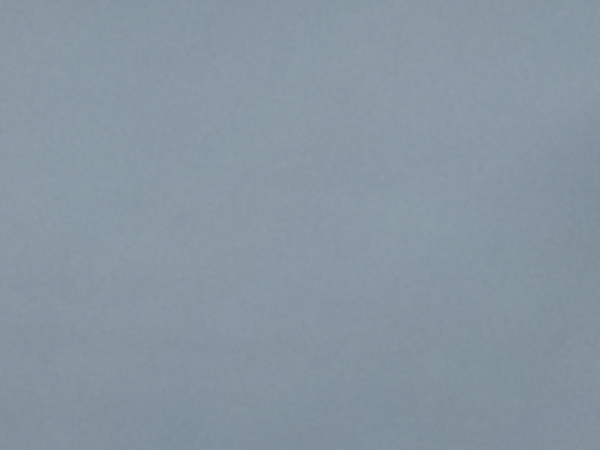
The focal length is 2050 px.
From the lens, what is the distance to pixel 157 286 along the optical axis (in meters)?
0.14

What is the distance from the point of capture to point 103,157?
12.8cm

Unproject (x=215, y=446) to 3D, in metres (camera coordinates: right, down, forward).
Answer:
(-0.006, 0.016, 0.145)

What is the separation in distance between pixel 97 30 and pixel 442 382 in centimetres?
3.6

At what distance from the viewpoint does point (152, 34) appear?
123 millimetres

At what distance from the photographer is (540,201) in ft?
0.43

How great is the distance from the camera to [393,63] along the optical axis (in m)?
0.12

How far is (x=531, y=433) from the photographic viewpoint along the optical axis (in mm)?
144

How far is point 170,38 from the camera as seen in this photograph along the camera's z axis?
0.404 ft

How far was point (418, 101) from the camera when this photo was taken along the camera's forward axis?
0.13 m

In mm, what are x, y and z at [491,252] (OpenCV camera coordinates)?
(12, 2, 134)

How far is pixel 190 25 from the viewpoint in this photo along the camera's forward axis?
0.12 meters

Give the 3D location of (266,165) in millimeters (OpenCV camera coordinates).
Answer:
(-2, -4, 129)
